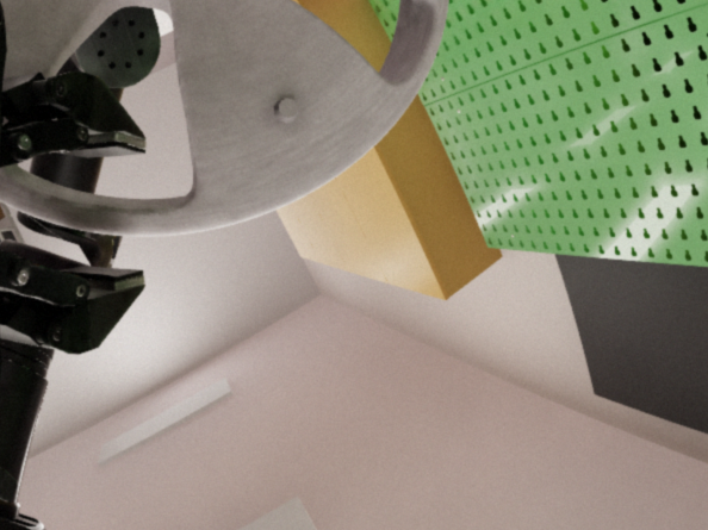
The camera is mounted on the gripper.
range to the gray spoked wheel at (280, 89) = 18.4 cm.
gripper approach offset of the spot at pixel (314, 118) = 3.0 cm.
the gray spoked wheel at (280, 89) height off gripper centerline, wrist view = 4.9 cm up.
the gray spoked wheel at (280, 89) lateral displacement from the gripper axis = 6.0 cm to the right.
the spot at pixel (199, 68) alignment move from the tool axis = 2.9 cm to the right, 5.7 cm up.
